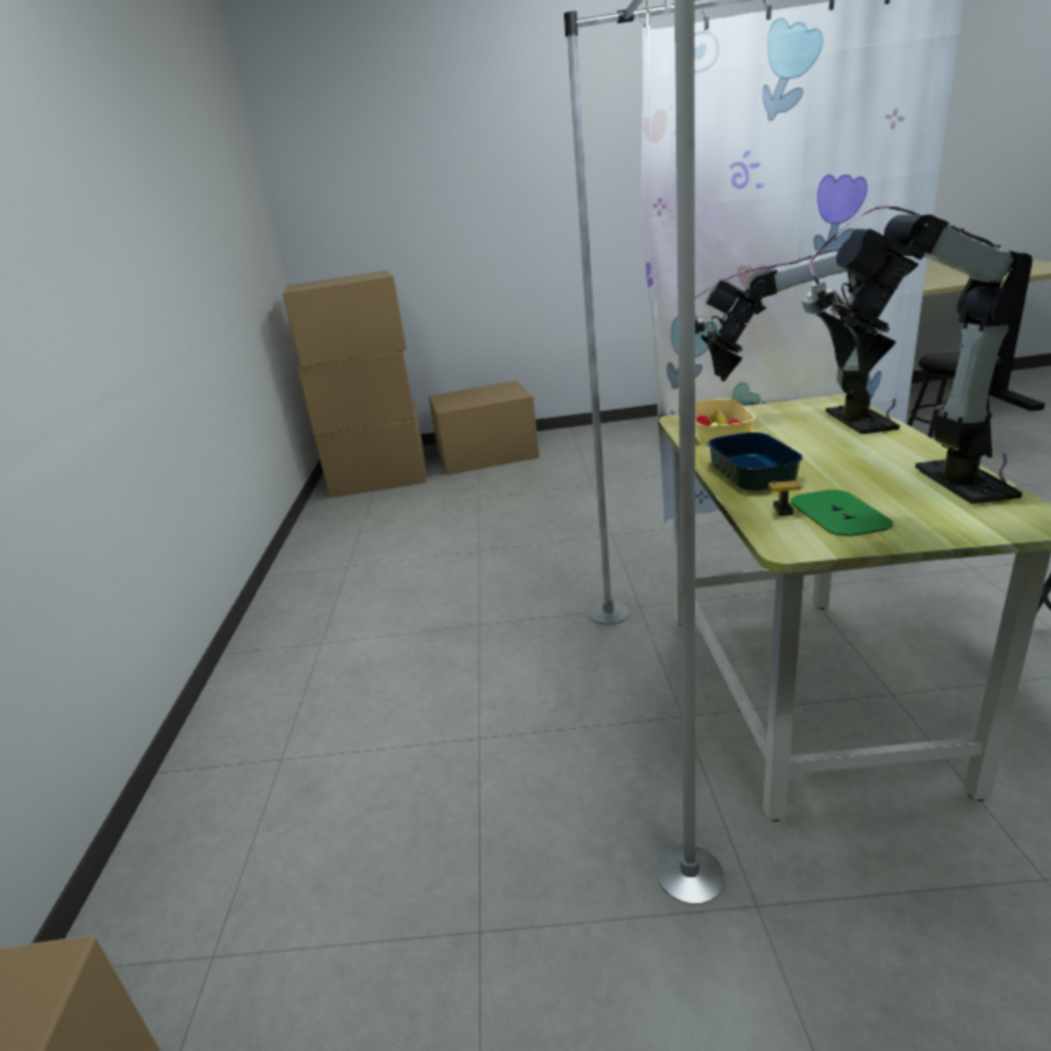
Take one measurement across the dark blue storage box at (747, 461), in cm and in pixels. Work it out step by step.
True span: about 22.1 cm
Endpoints: (711, 461), (801, 461)
Apparent span = 801 - 711 = 90 px
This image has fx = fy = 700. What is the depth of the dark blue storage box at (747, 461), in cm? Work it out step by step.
Depth = focal length * true span / apparent span = 700 * 22.1 / 90 = 171.9 cm
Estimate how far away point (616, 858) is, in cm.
164.6
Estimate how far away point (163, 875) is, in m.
1.774
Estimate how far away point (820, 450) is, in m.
1.794
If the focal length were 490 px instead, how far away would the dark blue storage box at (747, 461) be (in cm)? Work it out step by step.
Depth = focal length * true span / apparent span = 490 * 22.1 / 90 = 120.3 cm
